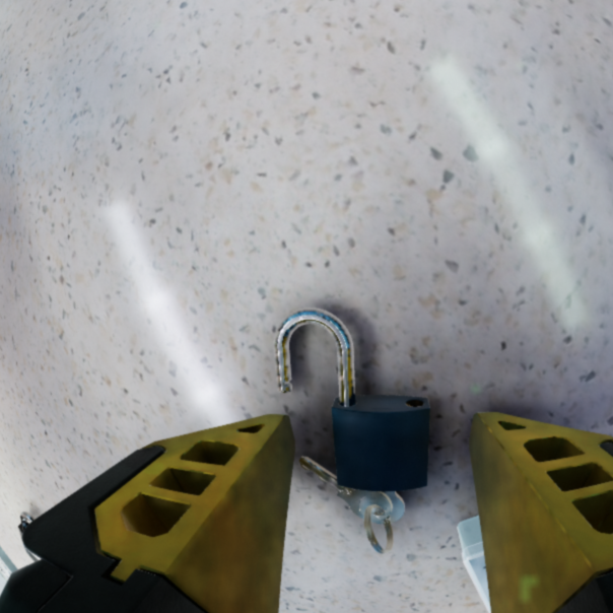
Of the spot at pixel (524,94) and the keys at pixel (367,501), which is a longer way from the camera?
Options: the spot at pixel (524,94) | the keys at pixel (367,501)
the keys at pixel (367,501)
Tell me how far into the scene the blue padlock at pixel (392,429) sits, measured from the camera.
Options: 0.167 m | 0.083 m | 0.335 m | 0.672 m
0.083 m
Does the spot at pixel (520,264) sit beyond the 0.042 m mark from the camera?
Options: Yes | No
Yes
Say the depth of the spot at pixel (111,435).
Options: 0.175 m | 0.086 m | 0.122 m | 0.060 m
0.122 m
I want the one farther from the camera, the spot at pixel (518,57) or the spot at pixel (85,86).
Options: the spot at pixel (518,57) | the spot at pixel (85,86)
the spot at pixel (85,86)
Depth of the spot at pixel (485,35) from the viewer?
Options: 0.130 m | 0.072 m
0.072 m
